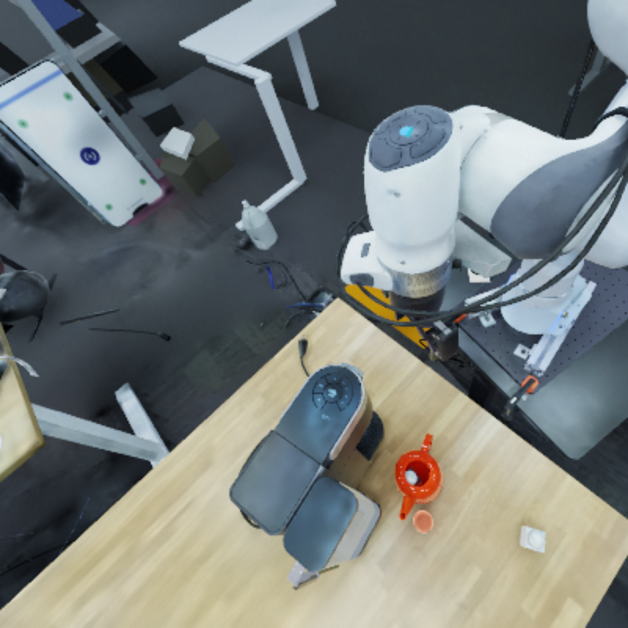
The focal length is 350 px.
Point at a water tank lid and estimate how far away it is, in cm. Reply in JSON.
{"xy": [313, 520], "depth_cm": 54.3}
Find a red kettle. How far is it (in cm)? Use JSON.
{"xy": [429, 484], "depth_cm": 73.6}
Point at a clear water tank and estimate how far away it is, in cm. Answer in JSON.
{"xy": [297, 576], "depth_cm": 54.0}
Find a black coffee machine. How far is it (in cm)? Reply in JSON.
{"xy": [314, 449], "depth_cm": 59.7}
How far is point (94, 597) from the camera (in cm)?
82.1
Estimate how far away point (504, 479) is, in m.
0.788
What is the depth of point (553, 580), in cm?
68.5
